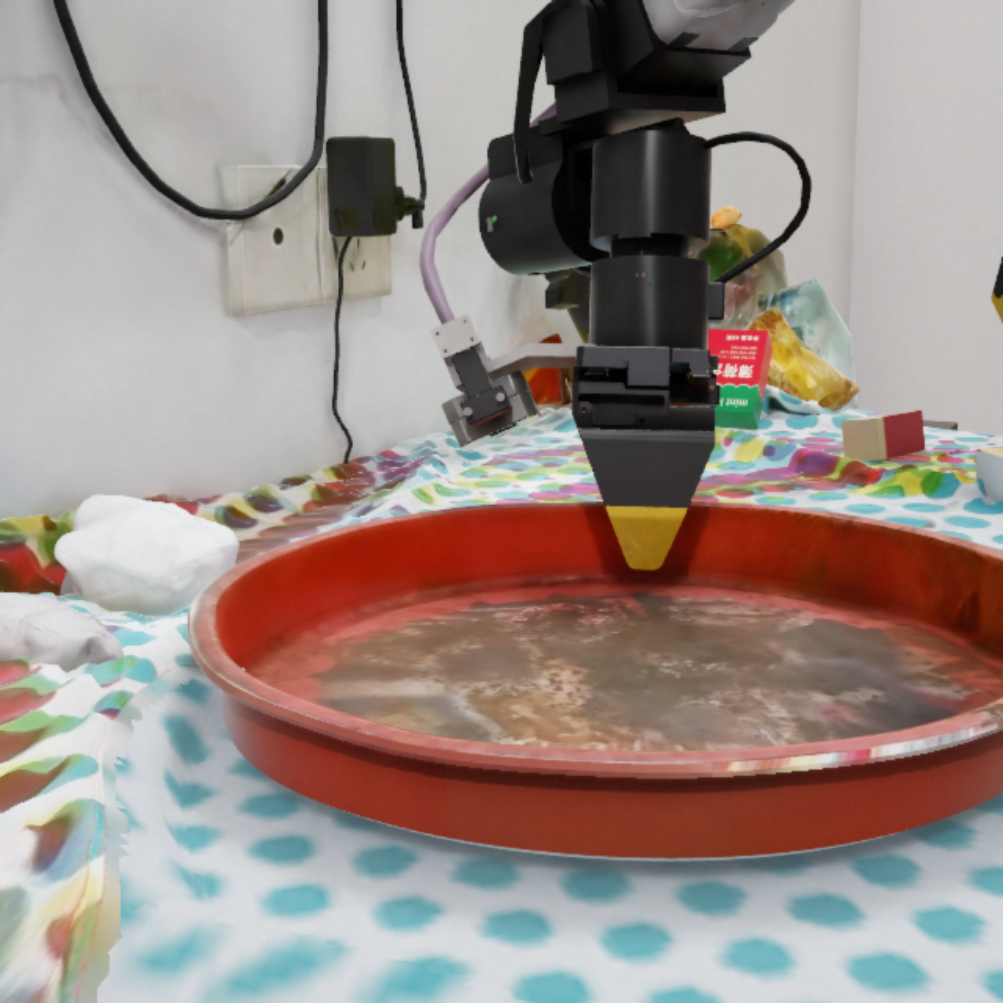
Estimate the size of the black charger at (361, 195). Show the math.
Real size ~ 6.1 cm
Endpoints: (360, 136), (363, 236)
Size in pixels = sqrt((363 - 360)**2 + (236 - 136)**2) = 100 px
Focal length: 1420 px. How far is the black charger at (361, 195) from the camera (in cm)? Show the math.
Distance = focal length * real size / size in pixels = 1420 * 6.1 / 100 = 86.6 cm
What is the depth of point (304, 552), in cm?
61.5
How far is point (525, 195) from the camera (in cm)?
70.9
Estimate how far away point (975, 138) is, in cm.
209.1
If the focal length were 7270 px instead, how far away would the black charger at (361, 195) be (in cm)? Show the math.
Distance = focal length * real size / size in pixels = 7270 * 6.1 / 100 = 443.5 cm
